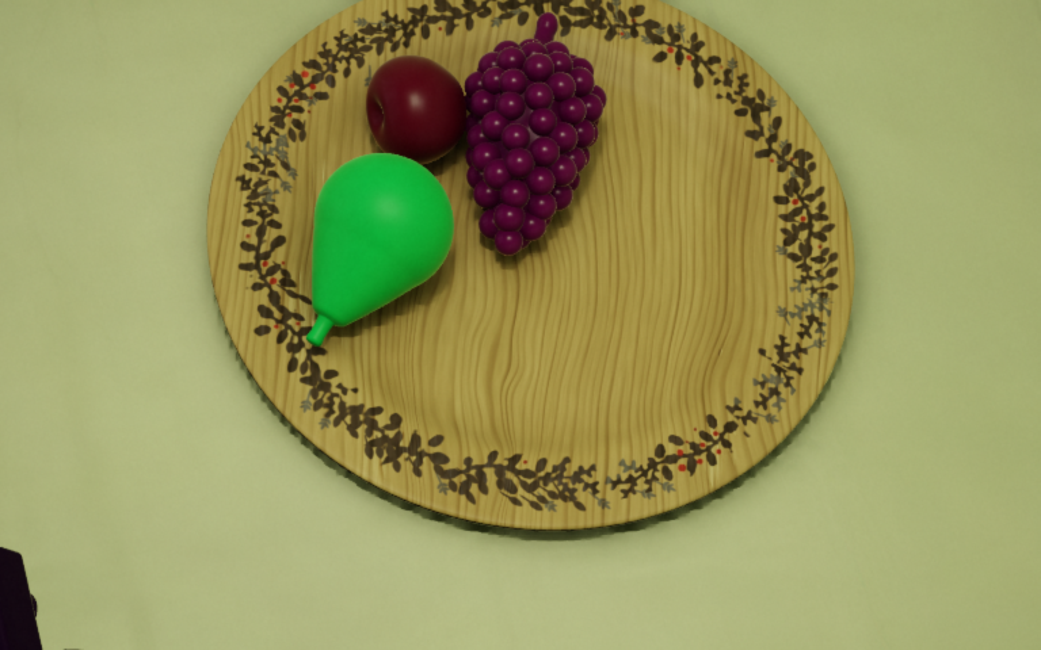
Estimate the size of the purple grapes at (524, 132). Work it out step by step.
True size ~ 7.9 cm
Endpoints: (477, 69), (573, 198)
Size in the image = sqrt((573 - 477)**2 + (198 - 69)**2) = 161 px
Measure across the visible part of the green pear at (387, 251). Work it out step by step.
True size ~ 6.3 cm
Endpoints: (313, 247), (447, 255)
Size in the image = sqrt((447 - 313)**2 + (255 - 247)**2) = 134 px
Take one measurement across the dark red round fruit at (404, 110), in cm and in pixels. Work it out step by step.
True size ~ 4.9 cm
Endpoints: (365, 110), (465, 110)
Size in the image = 465 - 365 = 100 px
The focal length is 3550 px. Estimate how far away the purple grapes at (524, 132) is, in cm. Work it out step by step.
Distance from the camera = focal length * true size / size in the image = 3550 * 7.9 / 161 = 174.2 cm
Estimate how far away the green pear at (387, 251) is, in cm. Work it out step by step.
Distance from the camera = focal length * true size / size in the image = 3550 * 6.3 / 134 = 166.9 cm
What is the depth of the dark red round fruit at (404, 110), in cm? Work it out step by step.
Distance from the camera = focal length * true size / size in the image = 3550 * 4.9 / 100 = 173.9 cm
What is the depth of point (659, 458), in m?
1.655
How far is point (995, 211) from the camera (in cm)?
176.1
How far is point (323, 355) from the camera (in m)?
1.662
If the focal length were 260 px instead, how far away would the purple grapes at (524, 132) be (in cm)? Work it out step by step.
Distance from the camera = focal length * true size / size in the image = 260 * 7.9 / 161 = 12.8 cm
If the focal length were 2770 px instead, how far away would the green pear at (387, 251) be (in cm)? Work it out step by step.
Distance from the camera = focal length * true size / size in the image = 2770 * 6.3 / 134 = 130.2 cm
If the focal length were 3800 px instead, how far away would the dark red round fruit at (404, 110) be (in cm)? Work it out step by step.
Distance from the camera = focal length * true size / size in the image = 3800 * 4.9 / 100 = 186.2 cm
